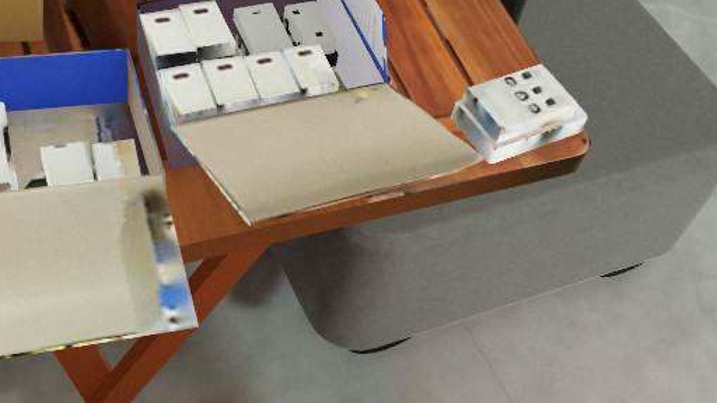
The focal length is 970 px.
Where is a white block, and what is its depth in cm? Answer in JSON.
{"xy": [189, 88], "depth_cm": 54.9}
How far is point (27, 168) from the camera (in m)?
0.55
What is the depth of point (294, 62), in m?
0.57
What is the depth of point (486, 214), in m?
0.97
